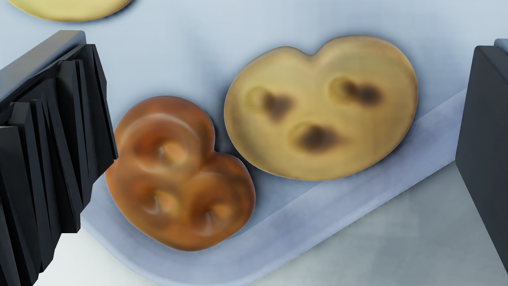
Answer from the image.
Q1. How much should the hand move in the plane perpendicular to the gripper's axis to point right at the reddish-brown pretzel cookie near (169, 184)?
1. left by 3.2cm, down by 4.8cm 2. left by 3.2cm, up by 4.8cm 3. right by 3.2cm, down by 4.8cm 4. right by 3.2cm, up by 4.8cm
A1. 1. left by 3.2cm, down by 4.8cm

Q2. to reach the point at (201, 140) do the jaws go right?
1. Yes 2. No
A2. 2. No

Q3. Teleop check — nudging the hand 7cm forward, would it still be short of the reddish-brown pretzel cookie near (169, 184)?
1. No 2. Yes
A3. 1. No

Q4. What translation of the gripper, in its own frame, lands the fingertips on the light brown pretzel cookie near (362, 111)?
1. right by 1.9cm, down by 2.5cm, forward by 5.5cm 2. right by 1.9cm, up by 2.5cm, forward by 5.5cm
A4. 1. right by 1.9cm, down by 2.5cm, forward by 5.5cm

